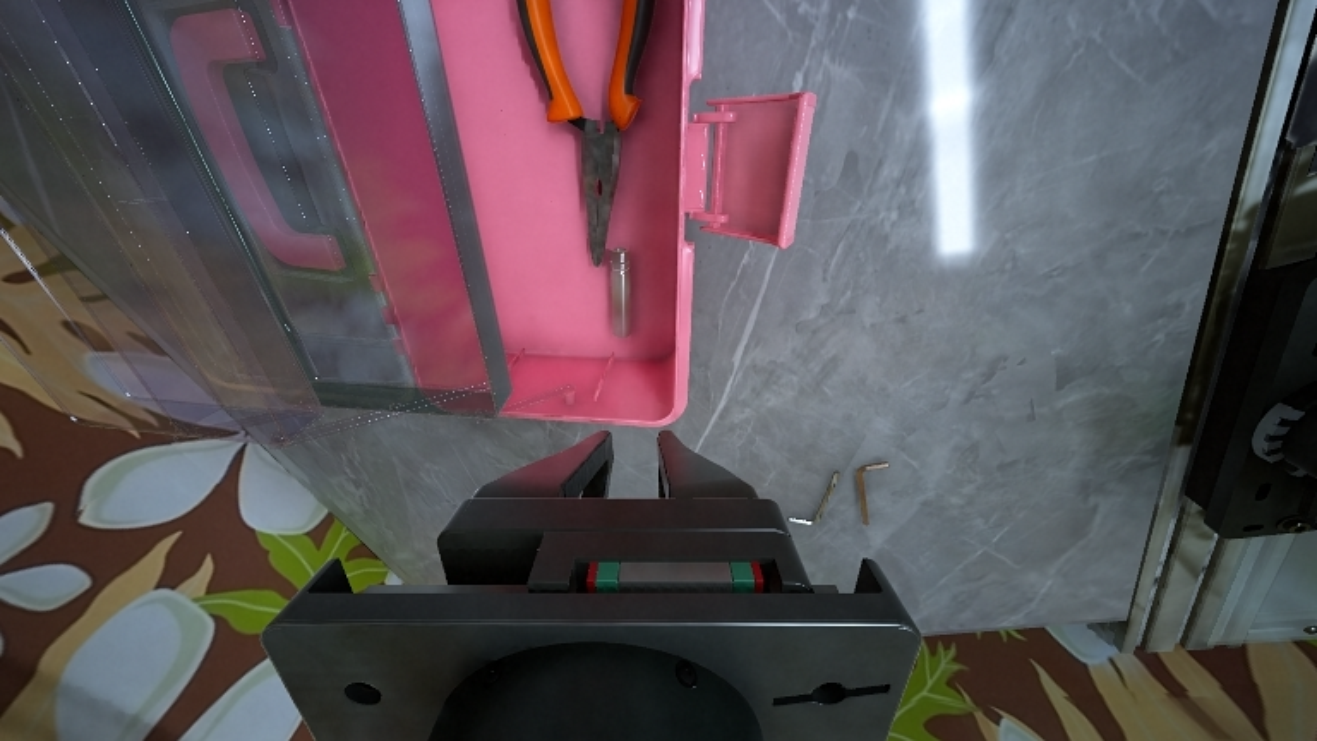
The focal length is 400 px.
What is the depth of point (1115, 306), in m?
0.24
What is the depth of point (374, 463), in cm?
37.8
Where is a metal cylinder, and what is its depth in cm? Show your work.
Position in the image: (618, 287)
Endpoints: (620, 247), (620, 337)
Size in the image = 337 - 247 = 90 px
Real size ~ 5.8 cm
Depth = focal length * real size / size in the image = 400 * 5.8 / 90 = 25.8 cm
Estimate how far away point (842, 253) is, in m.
0.24
